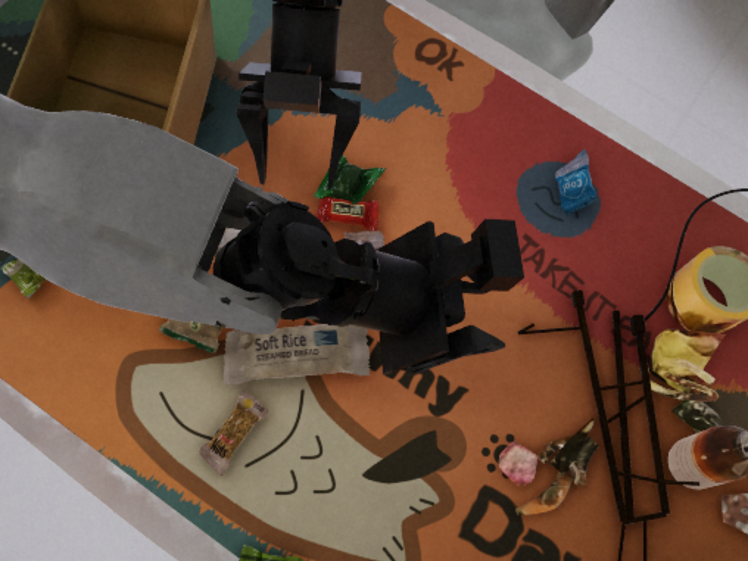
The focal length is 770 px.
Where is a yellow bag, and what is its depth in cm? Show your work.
Location: (689, 351)
Edge pixels: (681, 398), (689, 331)
Span in pixels = √((689 − 681)² + (398 − 331)²) = 67 px
Physical span ≈ 6.6 cm
Distance = focal length × physical span ÷ span in pixels = 770 × 6.6 ÷ 67 = 75.9 cm
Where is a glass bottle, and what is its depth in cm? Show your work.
Location: (716, 458)
Edge pixels: (706, 430), (725, 482)
Span in pixels = √((725 − 706)² + (482 − 430)²) = 55 px
Physical span ≈ 4.6 cm
Distance = focal length × physical span ÷ span in pixels = 770 × 4.6 ÷ 55 = 64.4 cm
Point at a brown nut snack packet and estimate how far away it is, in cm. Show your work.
Location: (237, 423)
Edge pixels: (209, 465), (257, 399)
Span in pixels = √((257 − 209)² + (465 − 399)²) = 82 px
Physical span ≈ 7.3 cm
Distance = focal length × physical span ÷ span in pixels = 770 × 7.3 ÷ 82 = 68.5 cm
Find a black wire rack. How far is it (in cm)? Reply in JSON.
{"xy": [623, 513], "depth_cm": 69.4}
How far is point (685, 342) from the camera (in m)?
0.727
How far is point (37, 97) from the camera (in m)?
0.749
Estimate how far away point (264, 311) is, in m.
0.473
